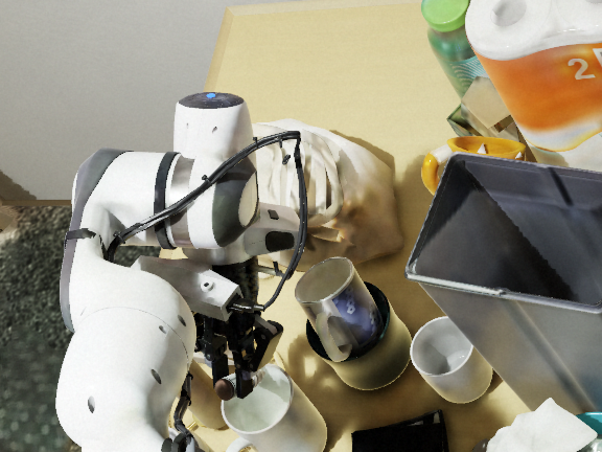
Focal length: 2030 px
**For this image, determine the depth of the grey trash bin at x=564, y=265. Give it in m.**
2.20 m

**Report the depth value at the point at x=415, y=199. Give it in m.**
2.53 m

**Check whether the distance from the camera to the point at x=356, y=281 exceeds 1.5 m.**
Yes

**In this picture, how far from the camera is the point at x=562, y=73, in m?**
2.25 m

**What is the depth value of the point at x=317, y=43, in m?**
2.72 m

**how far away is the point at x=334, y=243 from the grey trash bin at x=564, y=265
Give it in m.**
0.36 m

